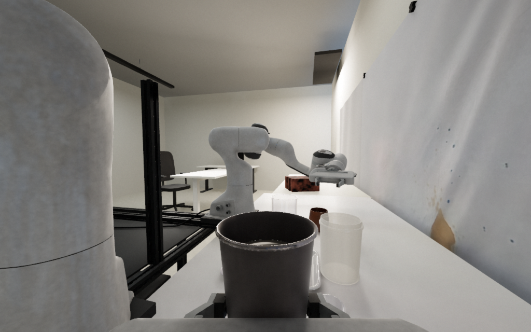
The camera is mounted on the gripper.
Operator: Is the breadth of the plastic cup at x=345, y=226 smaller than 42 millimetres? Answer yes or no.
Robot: No
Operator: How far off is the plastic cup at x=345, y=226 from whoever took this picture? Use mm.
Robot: 416
